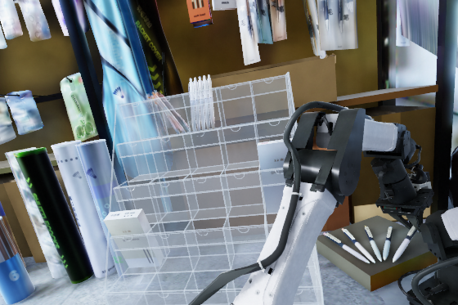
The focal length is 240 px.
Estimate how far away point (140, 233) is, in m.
0.514
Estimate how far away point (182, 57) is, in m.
0.932
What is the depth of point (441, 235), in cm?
44.5
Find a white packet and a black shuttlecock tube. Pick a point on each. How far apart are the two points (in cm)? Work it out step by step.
White packet: at (341, 33), depth: about 72.6 cm
Black shuttlecock tube: at (47, 202), depth: about 63.0 cm
Gap in the image plane: about 94.9 cm
Depth gap = 72.6 - 63.0 = 9.6 cm
Total distance = sqrt(gap in the image plane^2 + depth gap^2) = sqrt(94.9^2 + 9.6^2) = 95.4 cm
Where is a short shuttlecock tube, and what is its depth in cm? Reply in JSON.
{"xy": [18, 280], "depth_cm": 65.7}
